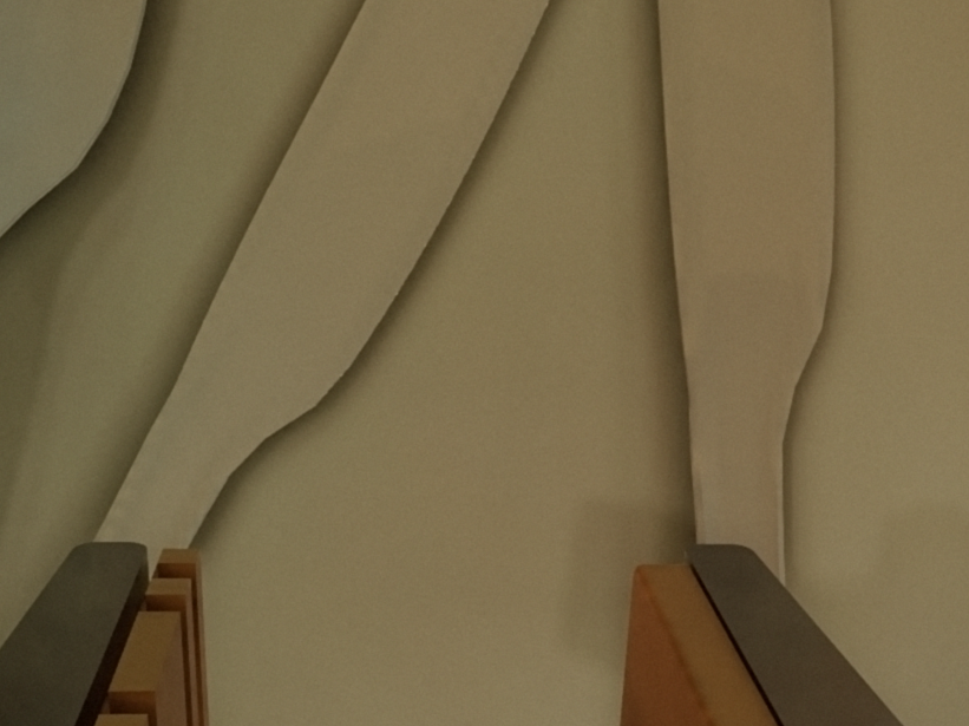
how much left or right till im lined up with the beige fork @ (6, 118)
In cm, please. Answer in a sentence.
Measured sideways from the fingers, the position of the beige fork @ (6, 118) is 3.5 cm to the left.
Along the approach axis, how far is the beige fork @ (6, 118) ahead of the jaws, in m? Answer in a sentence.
Measured along the approach axis, the fingertips are short of the beige fork @ (6, 118) by 0.060 m.
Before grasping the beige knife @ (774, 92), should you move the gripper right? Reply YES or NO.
YES.
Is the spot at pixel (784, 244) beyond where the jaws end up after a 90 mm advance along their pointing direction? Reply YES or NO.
NO.
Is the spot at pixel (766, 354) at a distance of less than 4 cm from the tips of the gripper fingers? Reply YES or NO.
NO.
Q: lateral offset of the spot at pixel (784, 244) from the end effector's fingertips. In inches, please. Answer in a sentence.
Measured sideways from the fingers, the position of the spot at pixel (784, 244) is 1.4 in to the right.
